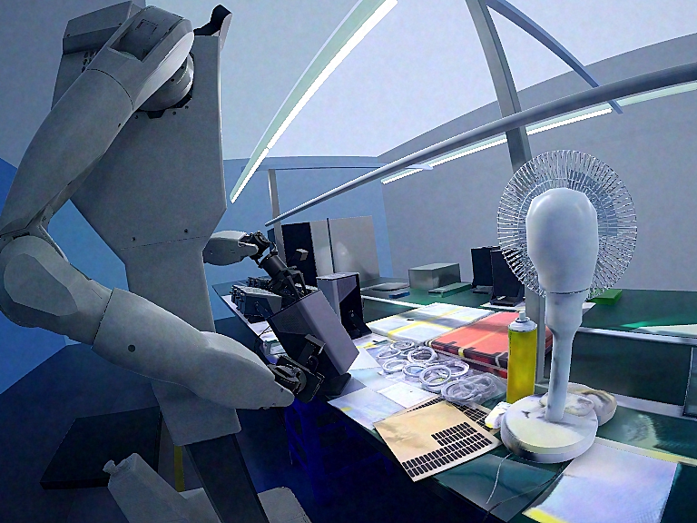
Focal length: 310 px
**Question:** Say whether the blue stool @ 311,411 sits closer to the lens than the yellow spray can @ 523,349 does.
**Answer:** No

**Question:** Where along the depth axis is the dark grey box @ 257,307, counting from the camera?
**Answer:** 1.731 m

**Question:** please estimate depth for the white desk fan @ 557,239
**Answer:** 0.371 m

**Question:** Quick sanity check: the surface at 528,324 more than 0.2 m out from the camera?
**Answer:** Yes

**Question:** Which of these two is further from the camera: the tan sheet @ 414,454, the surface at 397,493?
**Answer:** The surface at 397,493

